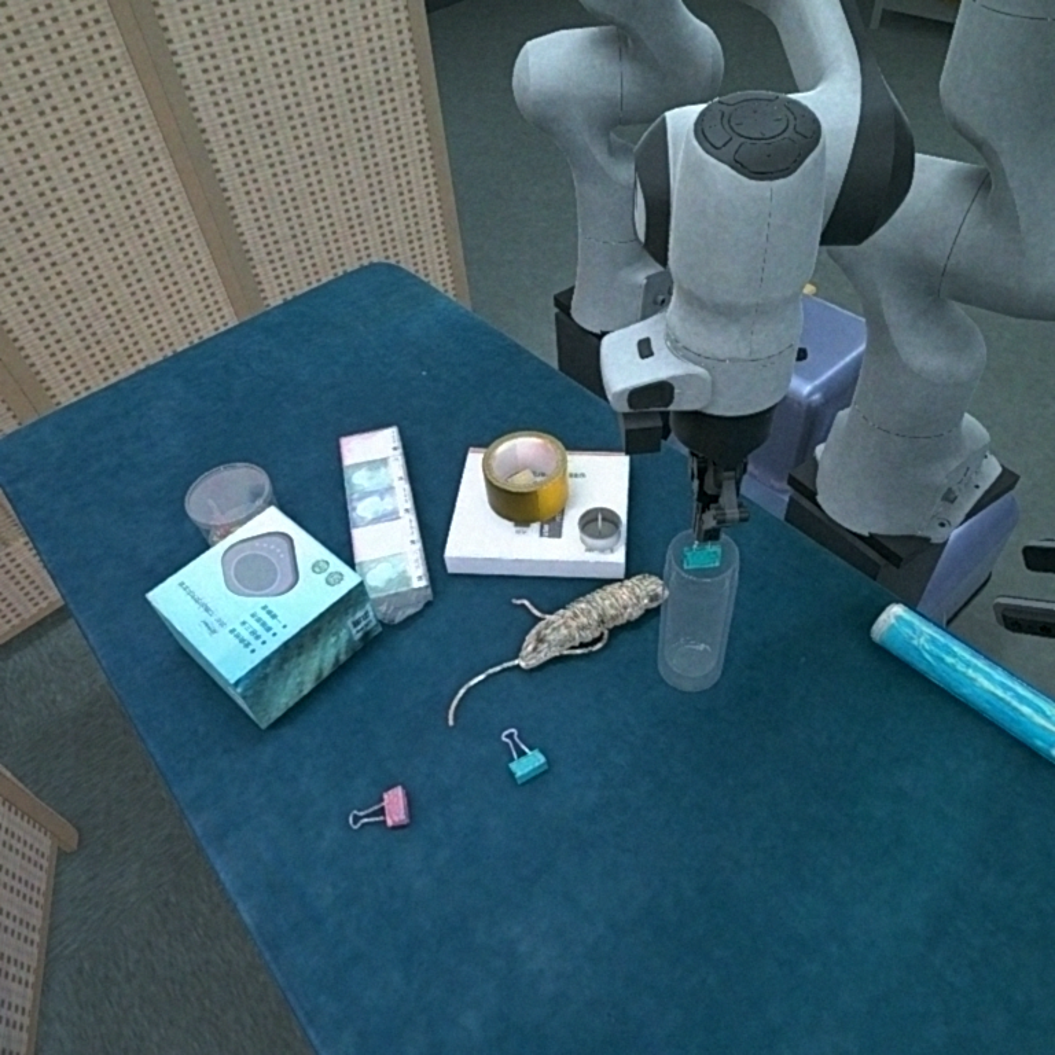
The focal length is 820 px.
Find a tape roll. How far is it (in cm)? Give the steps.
Pixel: (530, 502)
Edge pixels: (523, 431), (528, 523)
Apparent span = √((528 − 523)² + (523 − 431)²) = 92 px
Physical span ≈ 11.4 cm
Depth = focal length × physical span / apparent span = 820 × 11.4 / 92 = 101.6 cm
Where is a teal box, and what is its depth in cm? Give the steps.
Pixel: (264, 577)
Edge pixels: (200, 665), (332, 554)
Apparent span = √((332 − 200)² + (665 − 554)²) = 172 px
Physical span ≈ 17.7 cm
Depth = focal length × physical span / apparent span = 820 × 17.7 / 172 = 84.4 cm
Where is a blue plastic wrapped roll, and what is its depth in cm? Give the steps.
Pixel: (933, 658)
Edge pixels: (960, 699), (987, 659)
Apparent span = √((987 − 960)² + (699 − 659)²) = 48 px
Physical span ≈ 4.6 cm
Depth = focal length × physical span / apparent span = 820 × 4.6 / 48 = 78.6 cm
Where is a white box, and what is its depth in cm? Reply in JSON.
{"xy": [469, 544], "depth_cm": 95.5}
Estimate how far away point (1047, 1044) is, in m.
0.624
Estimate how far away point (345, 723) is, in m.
0.851
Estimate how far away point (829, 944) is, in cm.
68.1
